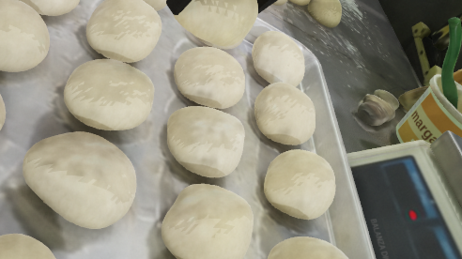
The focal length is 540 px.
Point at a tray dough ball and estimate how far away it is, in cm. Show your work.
Position in the image: (121, 102)
Edges: (67, 81), (151, 109)
Apparent span = √((151 - 67)² + (109 - 81)²) = 89 px
Real span ≈ 6.2 cm
Distance = focal length × real span / apparent span = 540 × 6.2 / 89 = 37.6 cm
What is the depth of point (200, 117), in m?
0.41
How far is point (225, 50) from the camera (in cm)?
58.9
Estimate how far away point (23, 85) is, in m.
0.37
